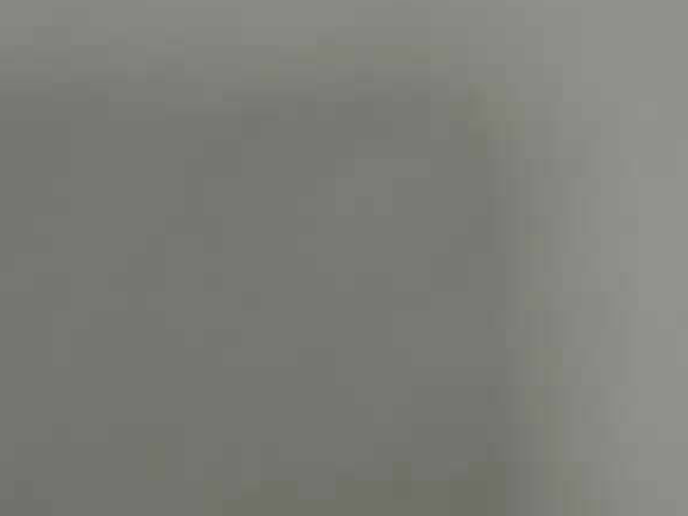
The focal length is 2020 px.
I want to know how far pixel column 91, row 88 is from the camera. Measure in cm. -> Pixel column 91, row 88 sits about 11.0cm away.
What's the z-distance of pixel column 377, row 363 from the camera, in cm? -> About 10.9cm.
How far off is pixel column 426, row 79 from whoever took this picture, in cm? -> Somewhere near 11.0cm.
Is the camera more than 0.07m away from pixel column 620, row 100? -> yes
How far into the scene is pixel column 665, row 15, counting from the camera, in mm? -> Somewhere near 110mm.
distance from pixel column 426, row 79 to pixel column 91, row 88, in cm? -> I get 1.8cm.
